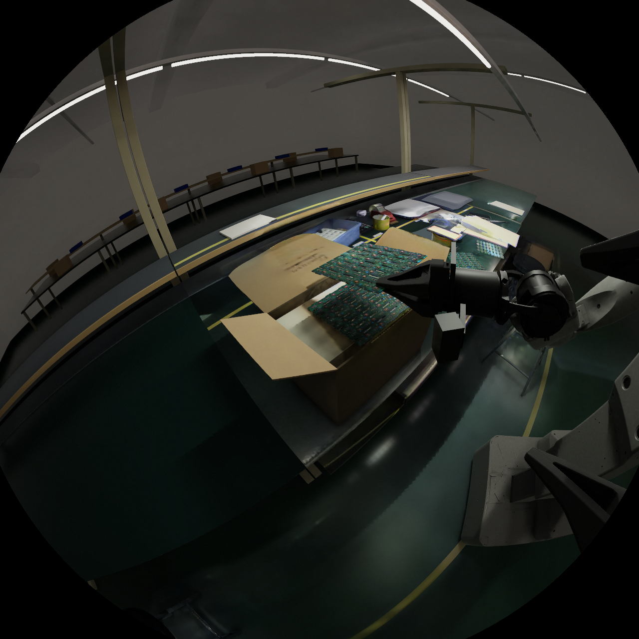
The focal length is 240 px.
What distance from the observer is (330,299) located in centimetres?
45.0

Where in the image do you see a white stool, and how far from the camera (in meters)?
[538, 362], 1.082 meters

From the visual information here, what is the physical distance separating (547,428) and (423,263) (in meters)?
1.54

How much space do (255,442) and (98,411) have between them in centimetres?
56.8

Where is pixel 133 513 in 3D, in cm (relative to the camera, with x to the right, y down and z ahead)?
(-40.9, 42.7, 29.3)

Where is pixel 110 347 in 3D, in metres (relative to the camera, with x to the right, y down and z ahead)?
(-0.840, 0.113, 0.712)

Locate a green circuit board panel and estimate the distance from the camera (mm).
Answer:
(367,258), 381 mm

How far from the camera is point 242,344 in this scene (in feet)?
1.02

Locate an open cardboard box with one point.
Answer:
[347, 388]

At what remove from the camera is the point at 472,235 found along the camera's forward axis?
0.99m

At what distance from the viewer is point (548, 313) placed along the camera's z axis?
0.18 m

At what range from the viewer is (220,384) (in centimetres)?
55.2

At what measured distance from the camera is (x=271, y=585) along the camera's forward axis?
0.59 meters

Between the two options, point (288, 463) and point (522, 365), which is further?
point (522, 365)

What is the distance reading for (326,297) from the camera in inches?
17.91

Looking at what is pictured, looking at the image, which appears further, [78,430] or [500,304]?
[78,430]

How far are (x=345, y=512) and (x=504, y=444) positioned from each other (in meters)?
0.78

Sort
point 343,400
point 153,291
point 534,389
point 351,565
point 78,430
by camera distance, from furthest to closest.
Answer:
1. point 534,389
2. point 153,291
3. point 351,565
4. point 78,430
5. point 343,400

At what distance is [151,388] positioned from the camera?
55.5cm

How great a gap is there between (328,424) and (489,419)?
1.17m
